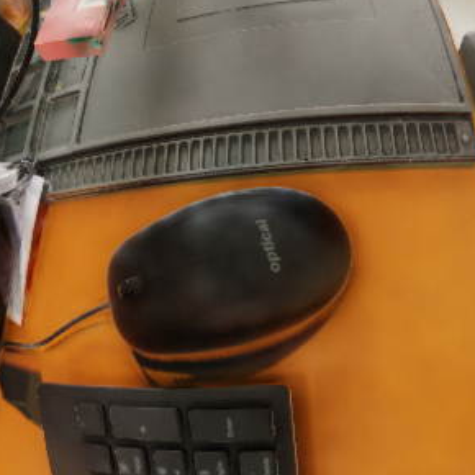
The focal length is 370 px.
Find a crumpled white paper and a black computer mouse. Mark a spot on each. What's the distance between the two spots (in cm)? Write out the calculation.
Crumpled white paper: at (31, 200), depth ≈ 18.1 cm
Black computer mouse: at (210, 289), depth ≈ 12.7 cm
Offset in the image plane ≈ 12.7 cm
Depth offset = 18.1 − 12.7 = 5.4 cm
Total distance = √(offset in the image plane² + depth offset²) = √(12.7² + 5.4²) = 13.8 cm
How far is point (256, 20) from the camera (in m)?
0.186
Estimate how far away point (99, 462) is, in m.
0.138
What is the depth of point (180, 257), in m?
0.130
